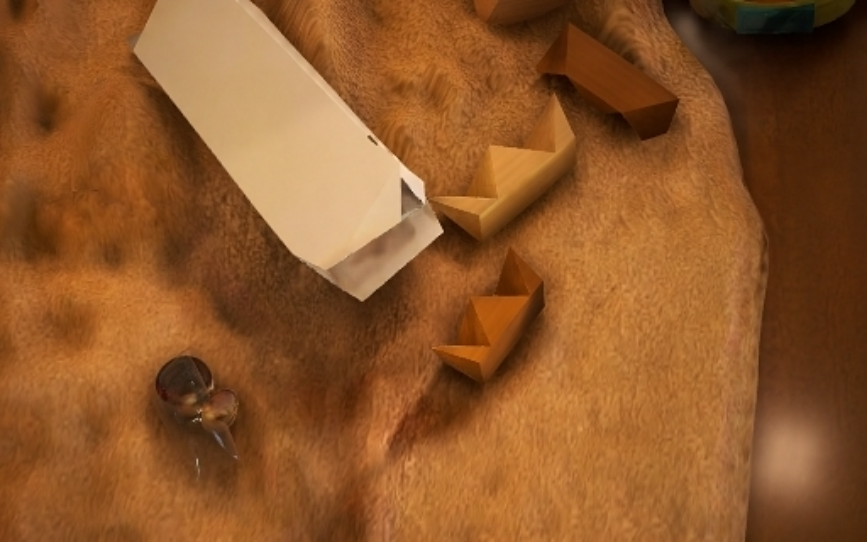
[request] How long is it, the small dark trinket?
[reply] At its longest, the small dark trinket measures roughly 50 mm.
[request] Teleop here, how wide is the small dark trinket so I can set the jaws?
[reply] The span of the small dark trinket from edge to edge is 33 mm.
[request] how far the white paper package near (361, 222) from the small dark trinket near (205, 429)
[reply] Measured in 3D, the distance from the white paper package near (361, 222) to the small dark trinket near (205, 429) is 106 mm.
